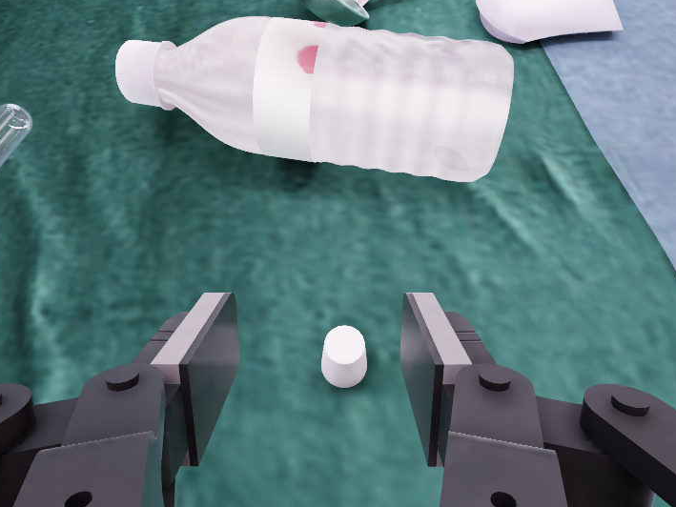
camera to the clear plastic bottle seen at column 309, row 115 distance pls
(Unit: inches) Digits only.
8.5

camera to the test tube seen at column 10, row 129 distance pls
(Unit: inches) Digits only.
10.2

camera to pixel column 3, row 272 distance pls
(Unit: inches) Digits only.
9.1

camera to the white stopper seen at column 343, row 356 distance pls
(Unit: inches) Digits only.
7.1

